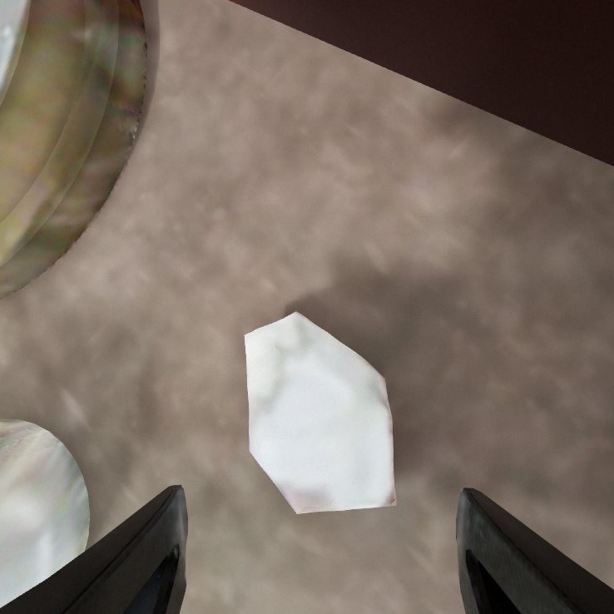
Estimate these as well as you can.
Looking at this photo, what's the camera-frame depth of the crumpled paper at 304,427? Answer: 104 millimetres
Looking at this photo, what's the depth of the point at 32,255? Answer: 149 millimetres
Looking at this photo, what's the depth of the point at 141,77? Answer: 154 millimetres
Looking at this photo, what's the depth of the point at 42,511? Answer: 131 millimetres
